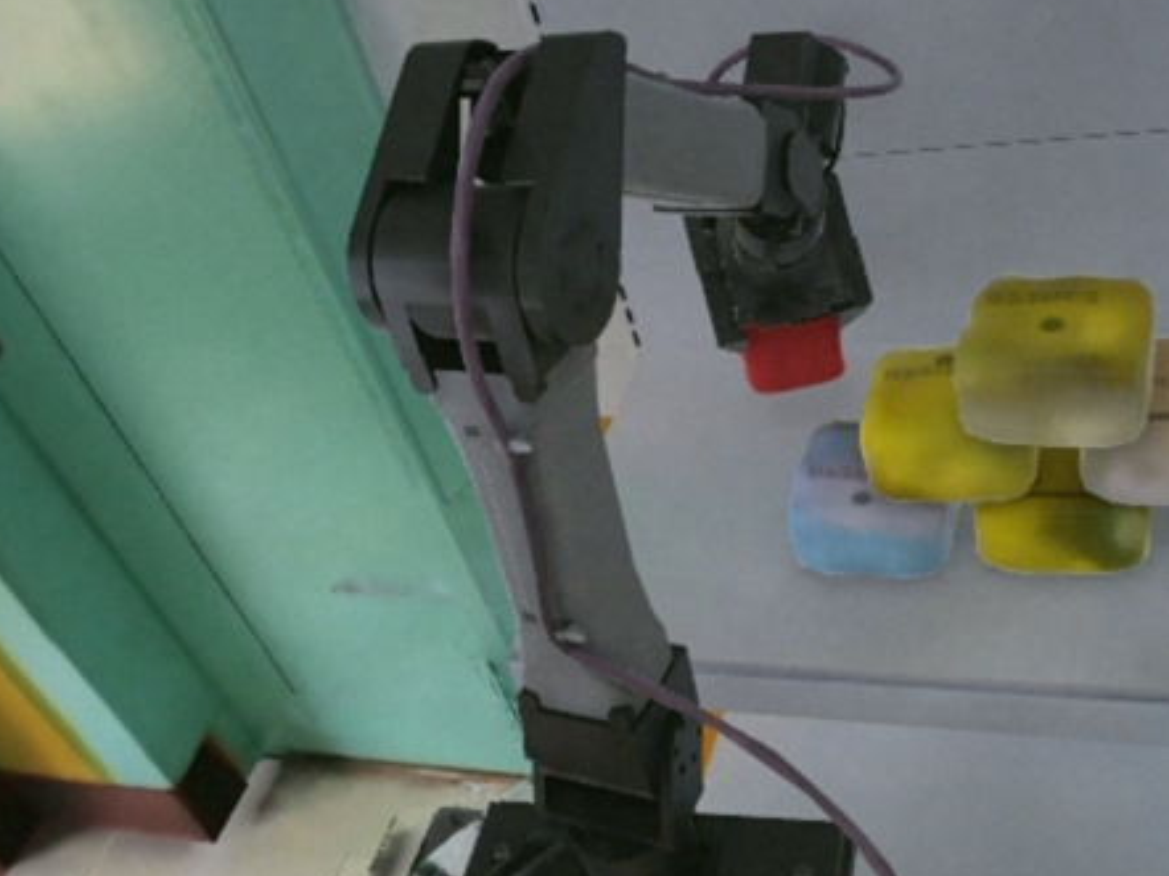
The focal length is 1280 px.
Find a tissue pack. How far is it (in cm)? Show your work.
Location: (1090, 374)
Edge pixels: (954, 359), (1153, 359)
Apparent span = 1153 - 954 = 199 px
True span ≈ 10.6 cm
Distance from the camera = focal length * true span / apparent span = 1280 * 10.6 / 199 = 68.2 cm
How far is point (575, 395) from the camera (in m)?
0.534
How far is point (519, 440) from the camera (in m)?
0.518
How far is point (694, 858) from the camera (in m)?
0.687
